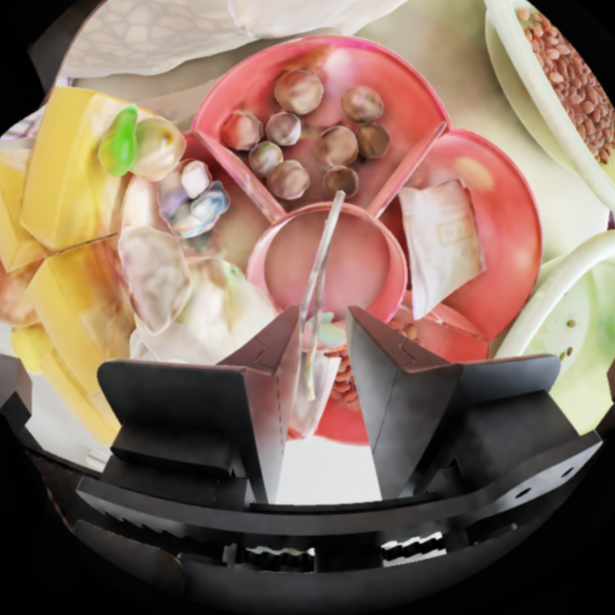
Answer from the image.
Measured from the camera, pixel (317,482) is 980 mm away.
Between pixel (186,107) and the snack packet at (446,257), the distance is 215 mm.
Measured from the camera, the farther of pixel (311,492) and the wrapped sweets at (201,209) is pixel (311,492).
The distance between the camera and the snack packet at (446,257) comes out to 157 mm.
